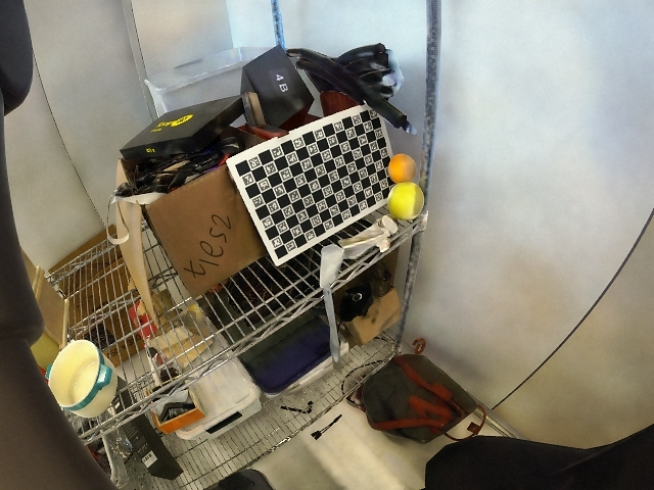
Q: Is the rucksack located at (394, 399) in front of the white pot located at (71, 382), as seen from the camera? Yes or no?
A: no
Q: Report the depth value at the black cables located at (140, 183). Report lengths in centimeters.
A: 44.7cm
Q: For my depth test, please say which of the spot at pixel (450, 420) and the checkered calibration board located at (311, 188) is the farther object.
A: the spot at pixel (450, 420)
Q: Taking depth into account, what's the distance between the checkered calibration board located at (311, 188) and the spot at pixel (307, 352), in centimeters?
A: 51.8cm
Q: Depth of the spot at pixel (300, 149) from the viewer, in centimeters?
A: 47.1cm
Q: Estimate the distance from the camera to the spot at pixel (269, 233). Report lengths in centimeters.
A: 49.3cm
